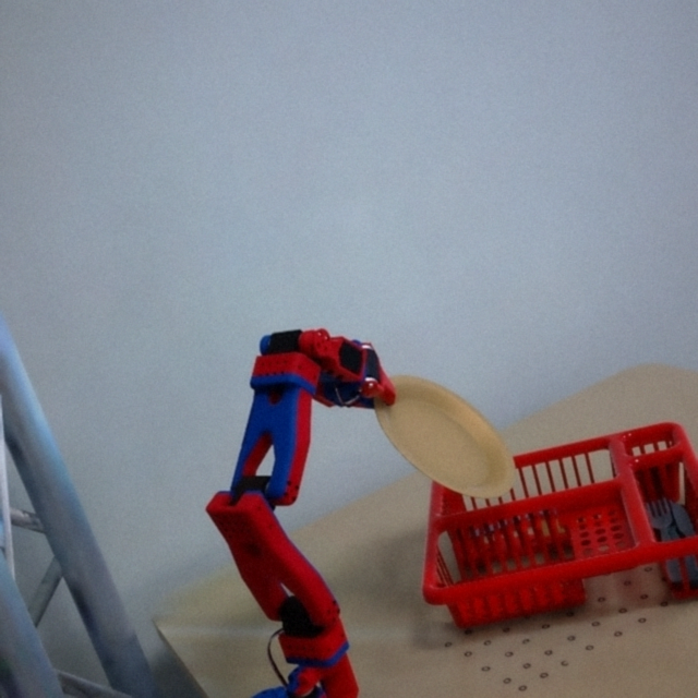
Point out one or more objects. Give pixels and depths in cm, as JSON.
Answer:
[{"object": "grey fork", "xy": [660, 524], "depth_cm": 113.4}, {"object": "red dish rack", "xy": [642, 540], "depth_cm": 100.5}, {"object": "tan plate", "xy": [425, 413], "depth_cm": 112.5}]

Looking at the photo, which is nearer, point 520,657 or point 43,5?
point 520,657

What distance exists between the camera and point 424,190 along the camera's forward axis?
1.513 meters

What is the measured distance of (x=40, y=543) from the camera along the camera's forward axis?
135.6cm

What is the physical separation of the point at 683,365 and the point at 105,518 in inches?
36.89

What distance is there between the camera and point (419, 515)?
1.353 m

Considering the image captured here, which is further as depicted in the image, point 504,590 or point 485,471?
point 485,471

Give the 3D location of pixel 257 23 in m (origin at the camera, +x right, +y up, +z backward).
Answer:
(-0.115, 0.410, -1.381)

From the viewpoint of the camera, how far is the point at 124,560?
140.4 centimetres

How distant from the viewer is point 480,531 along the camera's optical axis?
1155 mm

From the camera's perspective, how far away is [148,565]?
141.9 cm

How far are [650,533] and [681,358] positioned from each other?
790mm

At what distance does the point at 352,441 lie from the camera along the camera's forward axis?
1.520 meters

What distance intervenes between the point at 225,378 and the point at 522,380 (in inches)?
18.23

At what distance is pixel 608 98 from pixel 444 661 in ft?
3.048

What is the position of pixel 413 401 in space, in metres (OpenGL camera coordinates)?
(0.067, -0.055, -1.131)

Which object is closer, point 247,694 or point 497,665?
point 497,665

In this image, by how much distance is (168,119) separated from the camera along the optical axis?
135.0cm
